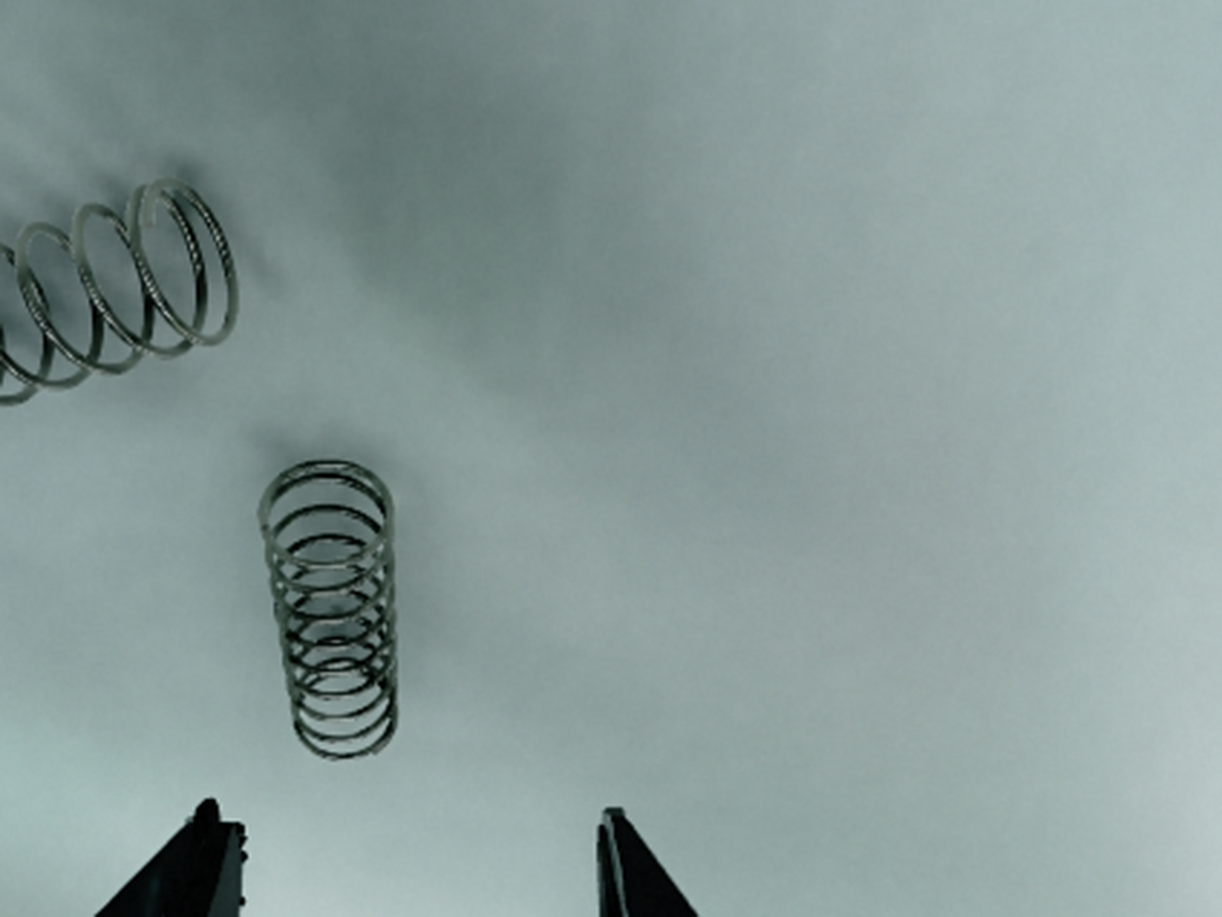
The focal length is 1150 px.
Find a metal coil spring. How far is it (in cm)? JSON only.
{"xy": [344, 563], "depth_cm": 12.9}
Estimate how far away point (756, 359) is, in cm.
12.6
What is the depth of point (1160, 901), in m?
0.246
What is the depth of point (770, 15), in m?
0.096
